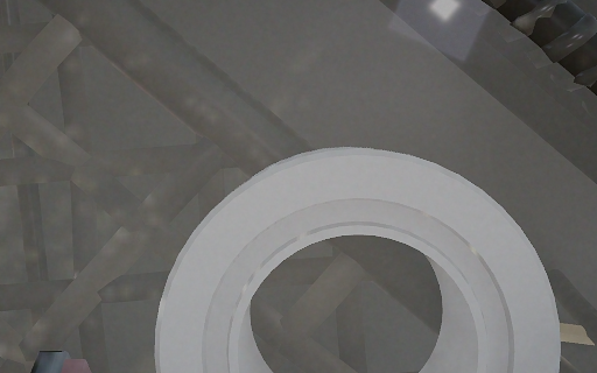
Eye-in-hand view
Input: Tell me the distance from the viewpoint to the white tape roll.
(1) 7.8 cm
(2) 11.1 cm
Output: (2)
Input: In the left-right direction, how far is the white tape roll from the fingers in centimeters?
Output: right 1.7 cm
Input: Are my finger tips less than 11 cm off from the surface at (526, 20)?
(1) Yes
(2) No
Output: (1)
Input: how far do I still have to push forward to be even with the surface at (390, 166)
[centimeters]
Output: 1.3 cm
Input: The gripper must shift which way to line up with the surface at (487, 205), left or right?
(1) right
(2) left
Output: (1)
